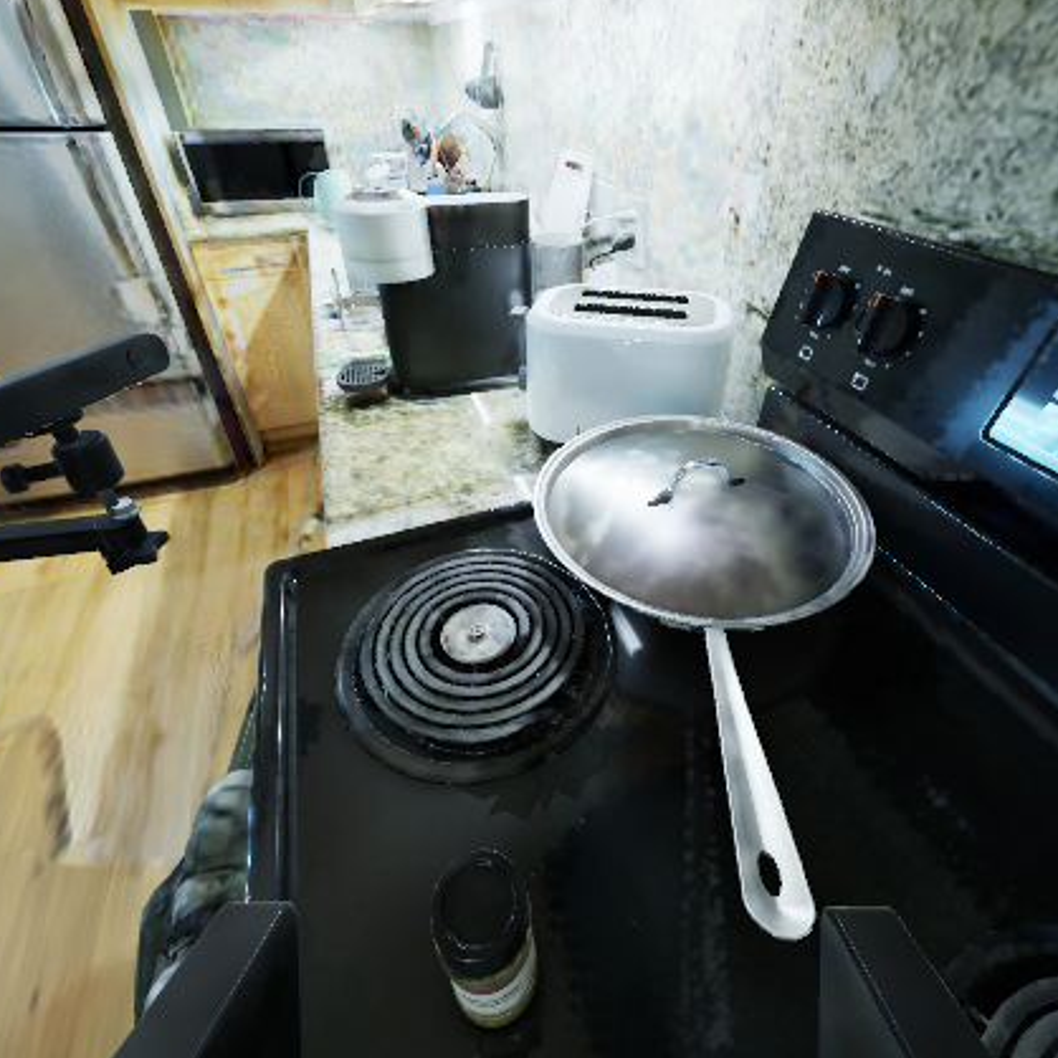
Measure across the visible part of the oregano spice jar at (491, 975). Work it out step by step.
Physical size ≈ 4.2 cm
Opposite edges: (455, 992), (536, 955)
Size in pixels = √((536 − 455)² + (992 − 955)²) = 89 px
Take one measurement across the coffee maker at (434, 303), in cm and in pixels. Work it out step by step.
Physical size ≈ 30.0 cm
Opposite edges: (430, 197), (438, 397)
Size in pixels = √((438 − 430)² + (397 − 197)²) = 200 px
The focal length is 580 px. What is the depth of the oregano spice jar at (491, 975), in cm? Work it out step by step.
Depth = focal length × physical size ÷ size in pixels = 580 × 4.2 ÷ 89 = 27.4 cm
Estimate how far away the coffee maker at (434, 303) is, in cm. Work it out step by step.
Depth = focal length × physical size ÷ size in pixels = 580 × 30.0 ÷ 200 = 87.0 cm
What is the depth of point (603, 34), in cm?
103.3
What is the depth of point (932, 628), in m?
0.50
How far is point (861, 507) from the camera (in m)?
0.55
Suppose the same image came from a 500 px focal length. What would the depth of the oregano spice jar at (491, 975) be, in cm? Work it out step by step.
Depth = focal length × physical size ÷ size in pixels = 500 × 4.2 ÷ 89 = 23.6 cm
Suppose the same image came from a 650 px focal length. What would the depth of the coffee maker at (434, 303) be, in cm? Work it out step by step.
Depth = focal length × physical size ÷ size in pixels = 650 × 30.0 ÷ 200 = 97.5 cm
